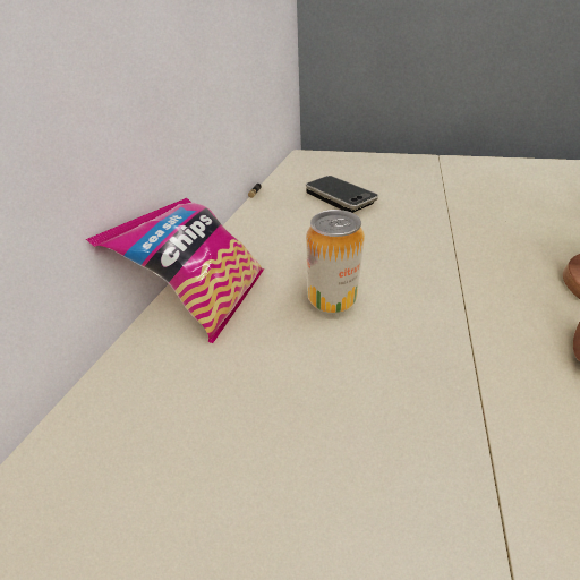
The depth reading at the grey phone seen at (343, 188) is 0.621 m.
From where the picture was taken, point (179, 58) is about 0.401 m away.
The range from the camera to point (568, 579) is 0.193 m.
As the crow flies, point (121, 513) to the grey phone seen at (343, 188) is 0.596 m.
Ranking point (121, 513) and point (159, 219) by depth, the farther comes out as point (159, 219).
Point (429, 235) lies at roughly 0.507 m from the camera.
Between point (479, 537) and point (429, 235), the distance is 0.412 m.
